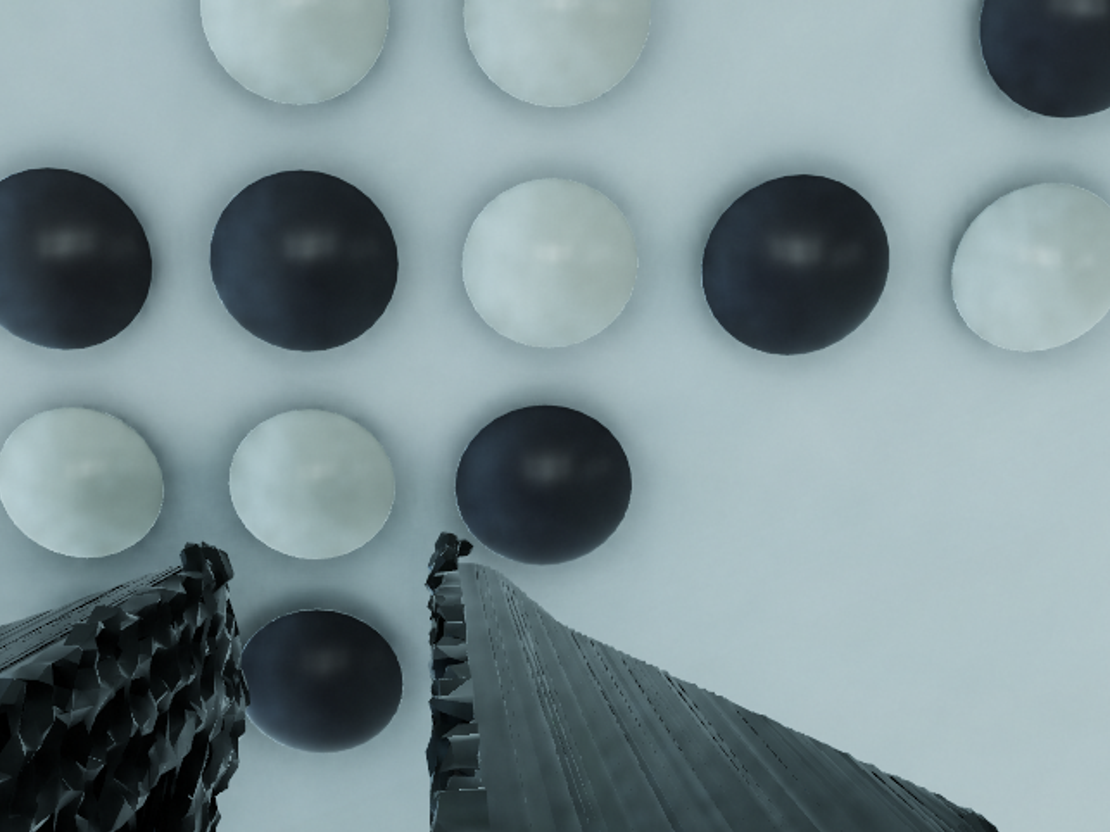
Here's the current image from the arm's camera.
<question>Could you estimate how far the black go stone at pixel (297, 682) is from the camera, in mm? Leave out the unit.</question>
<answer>144</answer>
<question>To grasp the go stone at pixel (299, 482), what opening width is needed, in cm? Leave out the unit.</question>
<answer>1.7</answer>
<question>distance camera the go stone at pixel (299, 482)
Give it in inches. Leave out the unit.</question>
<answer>5.3</answer>
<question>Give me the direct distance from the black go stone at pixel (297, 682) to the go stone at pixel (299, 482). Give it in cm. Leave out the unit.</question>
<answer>2.4</answer>
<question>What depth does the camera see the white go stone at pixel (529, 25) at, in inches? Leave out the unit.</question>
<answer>4.7</answer>
